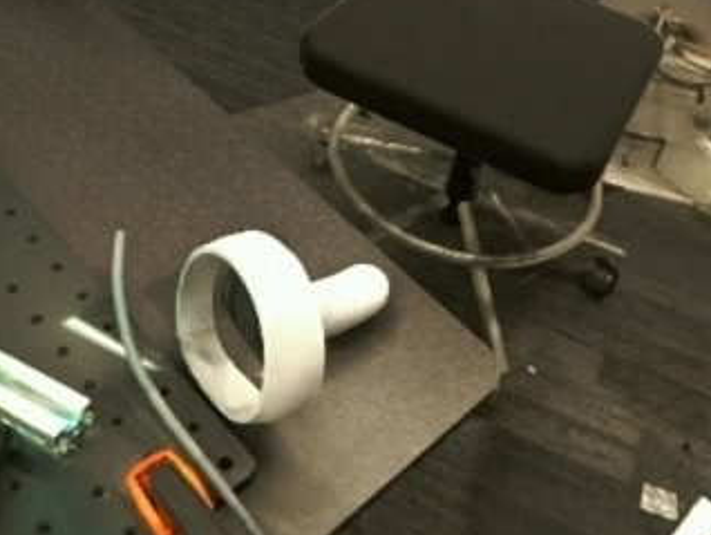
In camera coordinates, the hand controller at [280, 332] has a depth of 0.3 meters.
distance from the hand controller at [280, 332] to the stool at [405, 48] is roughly 0.8 meters
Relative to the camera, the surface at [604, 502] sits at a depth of 1.2 meters.
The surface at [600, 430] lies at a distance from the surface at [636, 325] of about 0.3 meters.
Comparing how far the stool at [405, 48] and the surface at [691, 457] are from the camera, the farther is the surface at [691, 457].
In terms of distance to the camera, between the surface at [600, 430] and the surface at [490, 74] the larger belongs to the surface at [600, 430].
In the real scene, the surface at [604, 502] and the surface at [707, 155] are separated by 1.0 meters, point to point.
